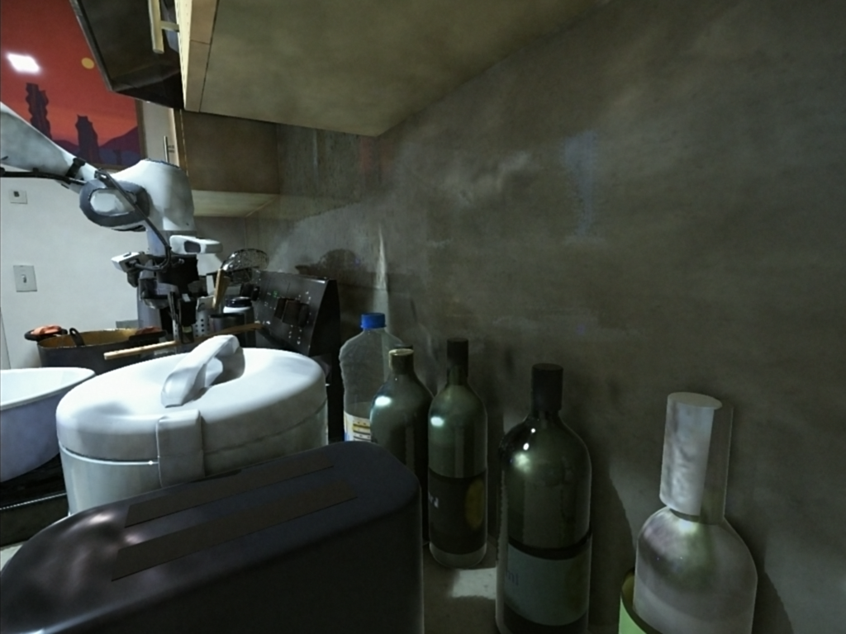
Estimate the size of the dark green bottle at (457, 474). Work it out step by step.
Actual size ≈ 27.7 cm
Edges: (457, 337), (457, 568)
Size in pixels = 568 - 337 = 231 px
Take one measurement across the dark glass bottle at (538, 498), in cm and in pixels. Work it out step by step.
Actual size ≈ 8.3 cm
Edges: (496, 498), (589, 499)
Size in pixels = sqrt((589 - 496)^2 + (499 - 498)^2) = 93 px
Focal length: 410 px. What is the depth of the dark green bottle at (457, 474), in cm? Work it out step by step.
Depth = focal length * actual size / size in pixels = 410 * 27.7 / 231 = 49.2 cm
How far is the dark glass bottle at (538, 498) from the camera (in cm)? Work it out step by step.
Depth = focal length * actual size / size in pixels = 410 * 8.3 / 93 = 36.6 cm
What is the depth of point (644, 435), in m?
0.345
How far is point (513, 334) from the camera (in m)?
0.472
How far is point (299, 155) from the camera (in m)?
1.159
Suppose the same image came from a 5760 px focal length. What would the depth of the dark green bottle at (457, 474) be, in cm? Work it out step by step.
Depth = focal length * actual size / size in pixels = 5760 * 27.7 / 231 = 690.7 cm
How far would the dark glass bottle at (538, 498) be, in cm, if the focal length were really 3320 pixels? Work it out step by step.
Depth = focal length * actual size / size in pixels = 3320 * 8.3 / 93 = 296.3 cm
